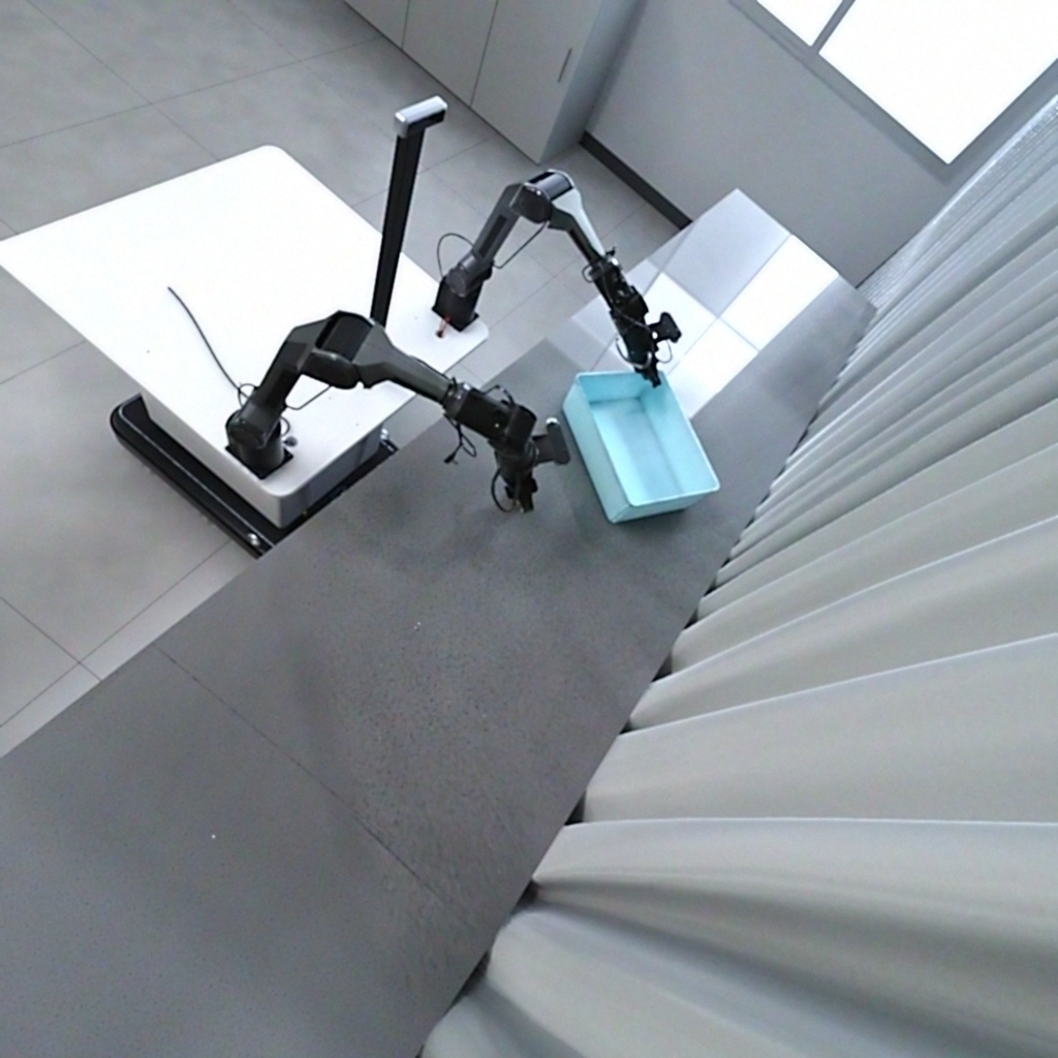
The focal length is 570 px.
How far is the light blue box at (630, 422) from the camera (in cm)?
126.5
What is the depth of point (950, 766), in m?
0.448
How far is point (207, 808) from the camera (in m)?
0.774
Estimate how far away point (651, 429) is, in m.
1.362
